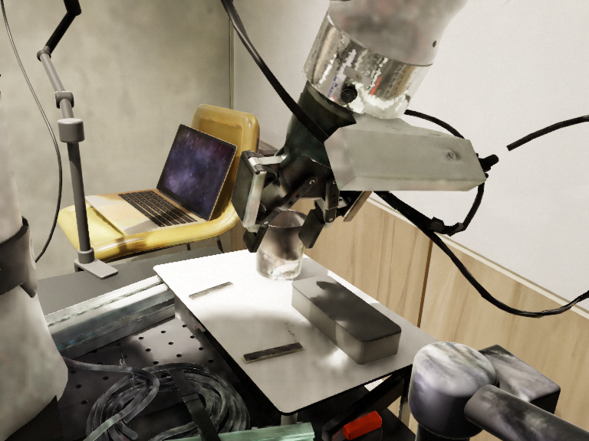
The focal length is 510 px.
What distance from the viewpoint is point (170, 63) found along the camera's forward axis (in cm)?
150.9

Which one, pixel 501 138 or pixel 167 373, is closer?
pixel 167 373

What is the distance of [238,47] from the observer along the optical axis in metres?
1.52

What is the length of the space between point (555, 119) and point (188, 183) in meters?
0.96

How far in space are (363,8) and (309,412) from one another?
360 mm

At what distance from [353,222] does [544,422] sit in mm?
967

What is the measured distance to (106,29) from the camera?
1397mm

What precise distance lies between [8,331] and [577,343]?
672 millimetres

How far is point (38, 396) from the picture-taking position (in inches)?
15.15

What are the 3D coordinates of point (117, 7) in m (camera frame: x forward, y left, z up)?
(1.391, 0.481, 0.582)

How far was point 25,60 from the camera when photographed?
4.369 ft

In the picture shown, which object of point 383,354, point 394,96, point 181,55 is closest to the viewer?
point 394,96

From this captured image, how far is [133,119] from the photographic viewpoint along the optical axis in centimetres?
151.4

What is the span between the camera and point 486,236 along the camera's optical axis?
79.5cm

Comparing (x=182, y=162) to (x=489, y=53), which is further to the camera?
(x=182, y=162)

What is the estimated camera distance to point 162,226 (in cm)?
123.0

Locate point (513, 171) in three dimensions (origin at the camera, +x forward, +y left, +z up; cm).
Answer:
(73.3, -31.4, 7.1)
